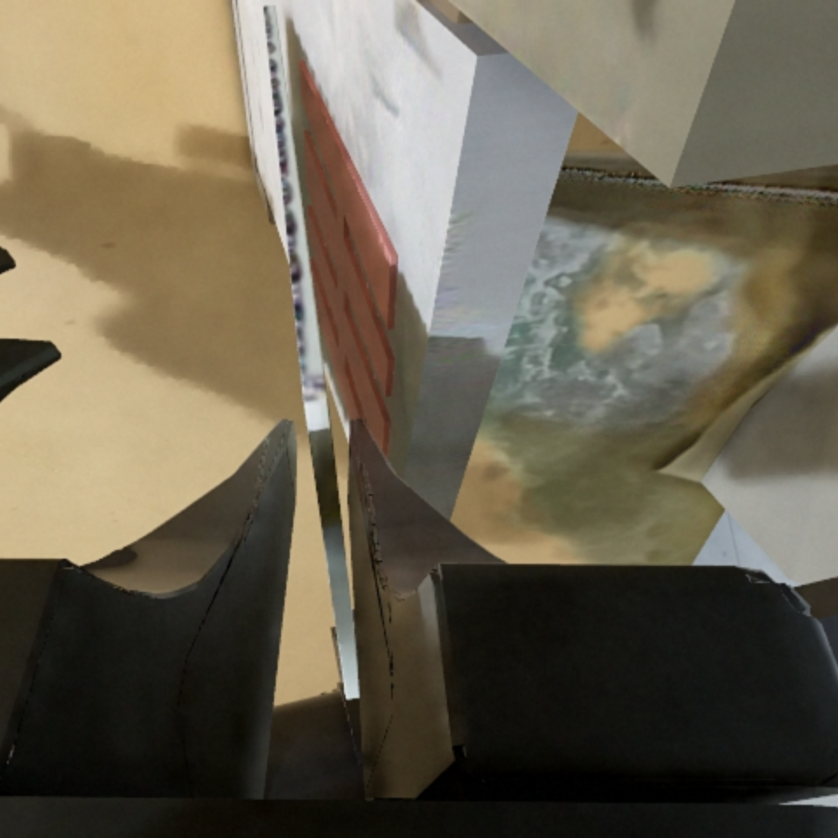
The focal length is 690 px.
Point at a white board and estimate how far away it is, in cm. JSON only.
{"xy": [308, 309], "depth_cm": 14.1}
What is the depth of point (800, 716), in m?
0.032
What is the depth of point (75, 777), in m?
0.040
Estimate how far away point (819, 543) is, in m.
0.842
